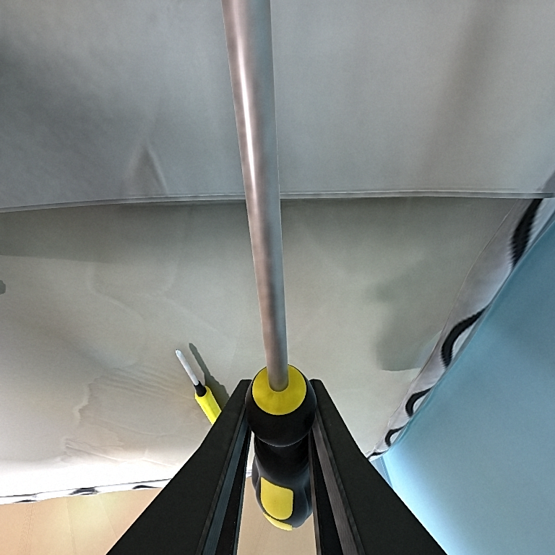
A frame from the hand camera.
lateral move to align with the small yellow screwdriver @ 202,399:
Left: 3 inches.
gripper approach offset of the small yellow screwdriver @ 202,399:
3 inches.
